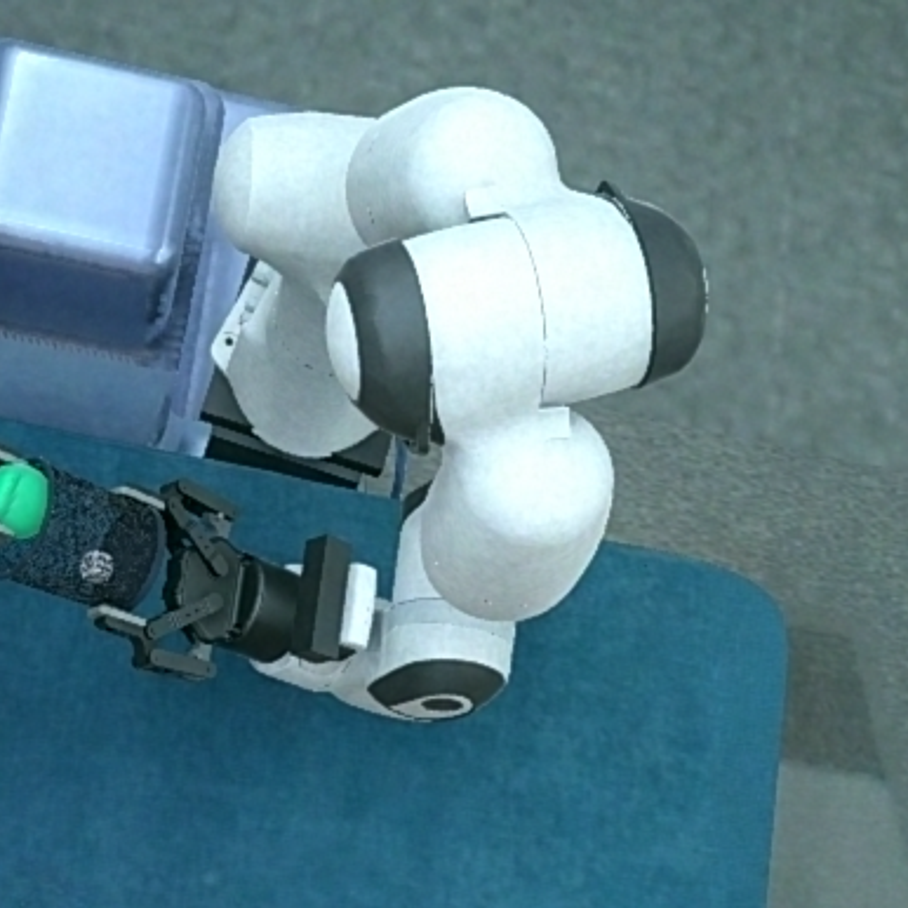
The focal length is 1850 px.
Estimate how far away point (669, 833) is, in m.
1.636
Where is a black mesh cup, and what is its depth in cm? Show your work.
Location: (139, 551)
Edges: (54, 594), (103, 487)
Apparent size = √((103 − 54)² + (594 − 487)²) = 118 px
Actual size ≈ 8.2 cm
Depth = focal length × actual size / apparent size = 1850 × 8.2 / 118 = 128.6 cm
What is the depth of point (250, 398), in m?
1.625
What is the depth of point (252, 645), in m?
1.381
